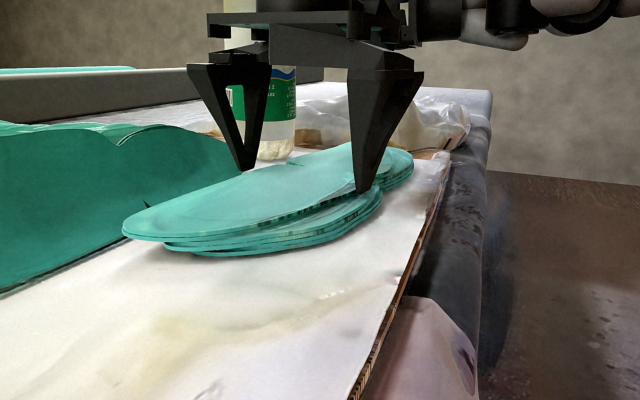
**Question:** For this image, determine the depth of the surface at (226, 247). (Unit: cm) Answer in a sentence.
**Answer:** The surface at (226, 247) sits about 21.4 cm away.

**Question:** Estimate how far from the lens the surface at (523, 329) is. (Unit: cm) Answer in a sentence.
**Answer:** It's 152.5 cm away.

**Question:** how far away is the surface at (225, 66) from the surface at (226, 247)
(Unit: cm) Tell me briefly.
**Answer:** Best guess: 13.2 cm.

**Question:** Find the depth of the surface at (103, 309). (Unit: cm) Tell me briefly.
**Answer:** Depth: 17.9 cm.

**Question:** How far does the camera sit from the surface at (225, 66), in cm? Answer in a sentence.
**Answer:** That's 28.8 cm.

**Question:** Which is closer: the surface at (193, 244), the surface at (402, 132)? Tell me briefly.
**Answer:** Closer: the surface at (193, 244)

